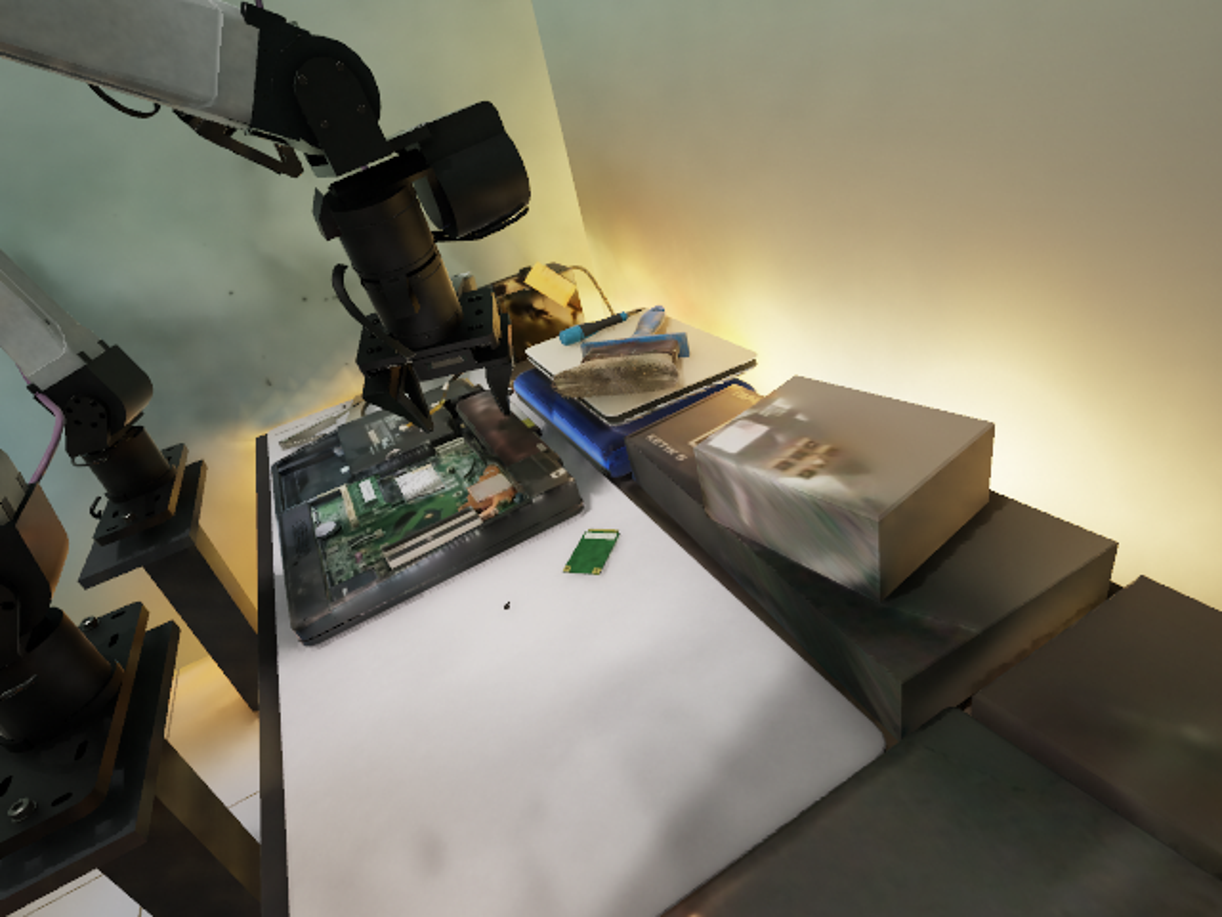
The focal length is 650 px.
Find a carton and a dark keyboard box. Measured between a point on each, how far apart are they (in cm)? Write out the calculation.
Carton: at (915, 478), depth ~ 33.2 cm
Dark keyboard box: at (1030, 562), depth ~ 34.0 cm
Difference across the image ~ 7.8 cm
Depth difference = 34.0 - 33.2 = 0.8 cm
Distance = sqrt(difference across the image**2 + depth difference**2) = sqrt(7.8**2 + 0.8**2) = 7.8 cm
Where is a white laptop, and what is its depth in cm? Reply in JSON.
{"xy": [707, 360], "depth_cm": 62.2}
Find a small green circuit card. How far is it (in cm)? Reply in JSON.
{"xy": [596, 556], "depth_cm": 48.4}
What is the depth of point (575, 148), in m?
0.891
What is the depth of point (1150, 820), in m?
0.261
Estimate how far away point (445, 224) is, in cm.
43.5
